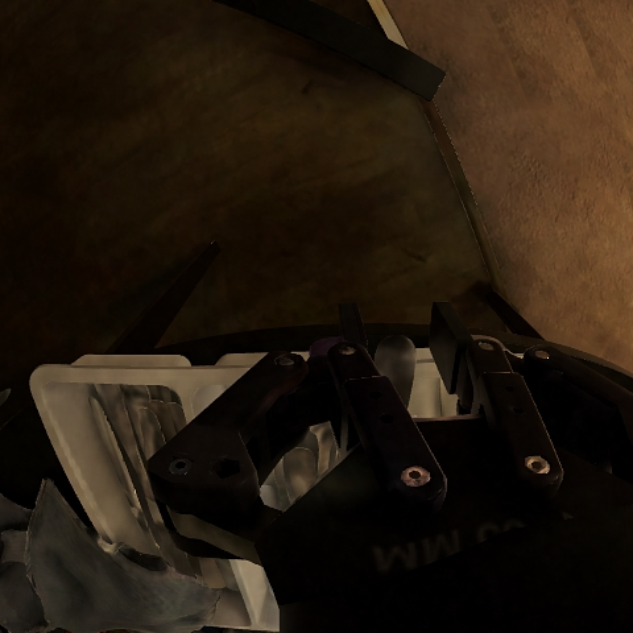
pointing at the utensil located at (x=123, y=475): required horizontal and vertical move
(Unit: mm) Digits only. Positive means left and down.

171, 138

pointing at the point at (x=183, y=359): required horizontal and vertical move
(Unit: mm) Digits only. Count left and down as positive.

108, 44

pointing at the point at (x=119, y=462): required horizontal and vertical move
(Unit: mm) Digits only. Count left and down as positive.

170, 125

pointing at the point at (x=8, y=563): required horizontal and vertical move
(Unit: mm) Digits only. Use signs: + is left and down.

343, 267

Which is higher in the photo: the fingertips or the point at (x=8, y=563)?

the fingertips

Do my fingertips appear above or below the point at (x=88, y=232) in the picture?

below

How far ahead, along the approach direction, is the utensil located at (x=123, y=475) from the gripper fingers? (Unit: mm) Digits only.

40

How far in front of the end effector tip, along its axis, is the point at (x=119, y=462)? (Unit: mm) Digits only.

40

